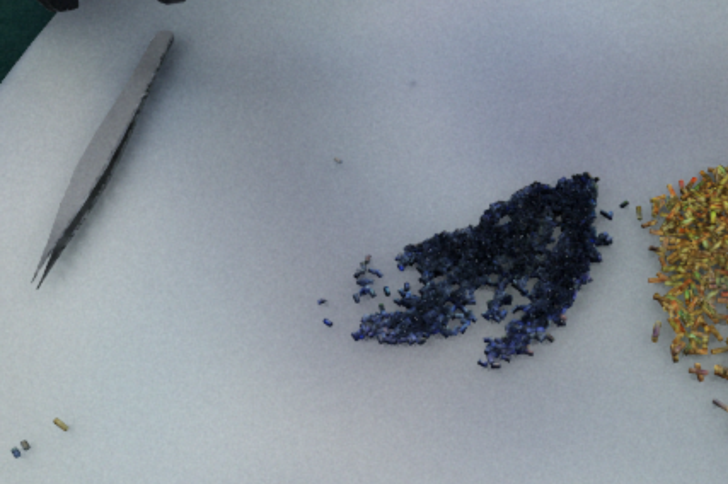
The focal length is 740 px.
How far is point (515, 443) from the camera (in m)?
0.170
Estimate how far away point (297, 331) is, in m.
0.193
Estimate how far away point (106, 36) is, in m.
0.280
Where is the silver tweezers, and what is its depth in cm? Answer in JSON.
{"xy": [96, 166], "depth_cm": 22.7}
